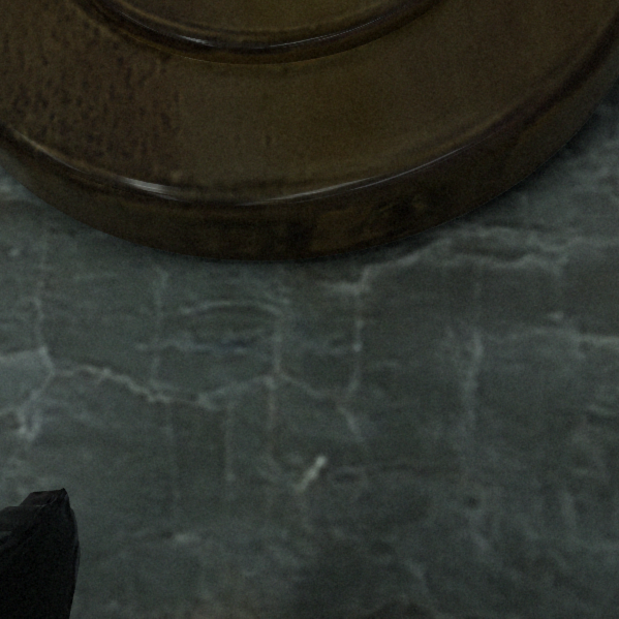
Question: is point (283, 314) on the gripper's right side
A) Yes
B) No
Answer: B

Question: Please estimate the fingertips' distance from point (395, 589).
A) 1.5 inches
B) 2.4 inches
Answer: B

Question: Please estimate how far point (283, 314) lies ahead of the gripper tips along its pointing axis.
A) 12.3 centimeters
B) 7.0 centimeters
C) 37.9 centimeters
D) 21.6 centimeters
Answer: B

